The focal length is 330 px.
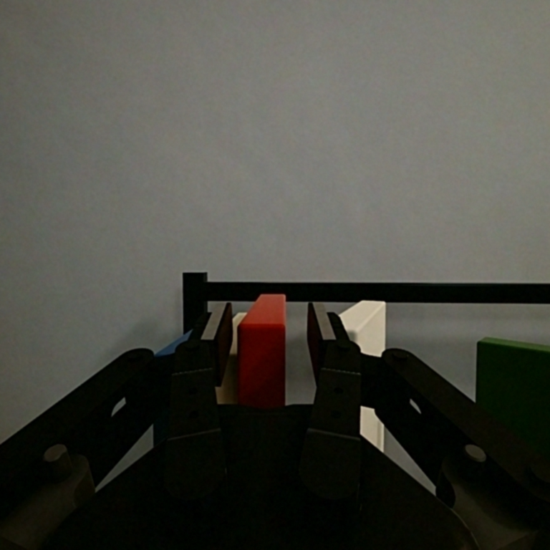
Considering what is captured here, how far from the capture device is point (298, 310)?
388 millimetres

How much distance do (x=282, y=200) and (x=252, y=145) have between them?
72mm

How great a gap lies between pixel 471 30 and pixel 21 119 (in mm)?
525

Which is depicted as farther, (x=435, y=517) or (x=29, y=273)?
(x=29, y=273)

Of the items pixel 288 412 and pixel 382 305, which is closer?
pixel 288 412

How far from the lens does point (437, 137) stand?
1.213 feet

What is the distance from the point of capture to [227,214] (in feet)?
1.276

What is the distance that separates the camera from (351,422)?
8.1 centimetres

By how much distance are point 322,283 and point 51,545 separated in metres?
0.293

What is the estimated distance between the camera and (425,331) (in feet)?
1.246

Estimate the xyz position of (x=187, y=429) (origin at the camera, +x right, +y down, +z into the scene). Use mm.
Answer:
(-21, 36, 79)

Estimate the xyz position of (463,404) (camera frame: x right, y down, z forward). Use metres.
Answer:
(0.053, 0.036, 0.094)

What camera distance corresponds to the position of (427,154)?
37.1 cm

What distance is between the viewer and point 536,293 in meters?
0.324

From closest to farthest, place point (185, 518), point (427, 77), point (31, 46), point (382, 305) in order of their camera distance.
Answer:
point (185, 518), point (382, 305), point (427, 77), point (31, 46)

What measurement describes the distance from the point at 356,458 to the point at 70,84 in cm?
49.3

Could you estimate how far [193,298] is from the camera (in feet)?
1.135
